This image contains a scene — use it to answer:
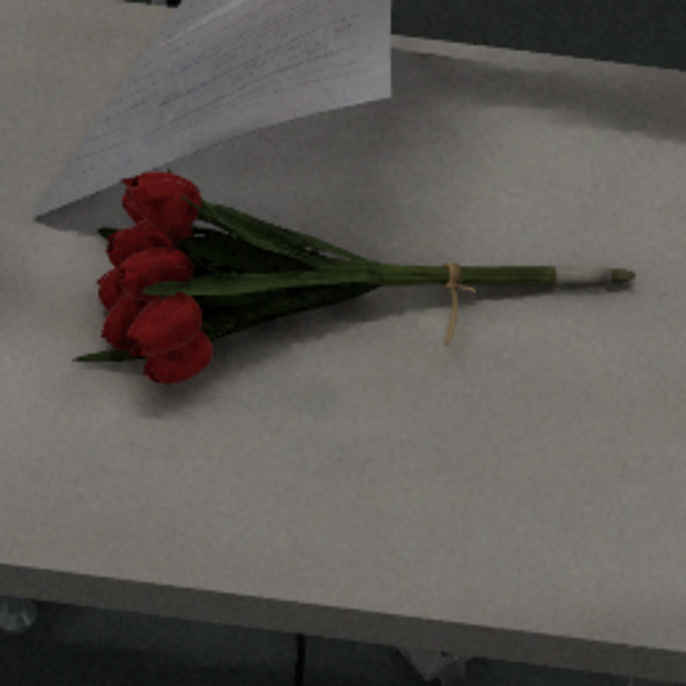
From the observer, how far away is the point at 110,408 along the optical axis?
100.4 centimetres

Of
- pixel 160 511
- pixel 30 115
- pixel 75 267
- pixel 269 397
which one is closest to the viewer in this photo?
pixel 160 511

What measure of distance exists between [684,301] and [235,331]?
0.972 feet

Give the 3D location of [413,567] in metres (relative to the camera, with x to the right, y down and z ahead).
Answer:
(0.038, 0.119, 0.916)

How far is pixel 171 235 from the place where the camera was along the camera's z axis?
1.070 meters

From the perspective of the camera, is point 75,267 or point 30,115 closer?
point 75,267

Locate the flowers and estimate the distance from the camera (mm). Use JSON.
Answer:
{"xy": [142, 285], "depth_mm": 996}

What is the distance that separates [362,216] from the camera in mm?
1159

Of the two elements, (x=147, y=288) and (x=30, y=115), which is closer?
(x=147, y=288)

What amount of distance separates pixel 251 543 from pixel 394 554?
3.03 inches

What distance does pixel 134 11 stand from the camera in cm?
136.2

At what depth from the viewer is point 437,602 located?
35.37 inches

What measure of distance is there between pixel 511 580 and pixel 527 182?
0.379m

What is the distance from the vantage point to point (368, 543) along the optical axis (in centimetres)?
92.9

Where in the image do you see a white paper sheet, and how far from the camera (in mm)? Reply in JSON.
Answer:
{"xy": [264, 41], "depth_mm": 1140}

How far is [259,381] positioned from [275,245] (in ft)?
0.272

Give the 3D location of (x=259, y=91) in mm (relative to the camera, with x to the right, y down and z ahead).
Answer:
(-54, -161, 1083)

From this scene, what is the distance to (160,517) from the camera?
94.0 centimetres

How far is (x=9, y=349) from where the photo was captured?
1041 millimetres
